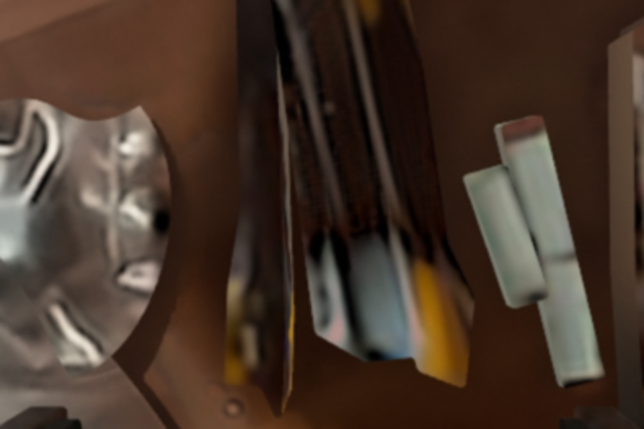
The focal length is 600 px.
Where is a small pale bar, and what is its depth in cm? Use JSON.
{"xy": [558, 256], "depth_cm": 12.1}
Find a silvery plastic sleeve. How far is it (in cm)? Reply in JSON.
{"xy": [93, 224], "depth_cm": 11.8}
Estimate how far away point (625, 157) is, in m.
0.114
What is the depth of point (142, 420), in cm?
12.2
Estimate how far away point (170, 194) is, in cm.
12.0
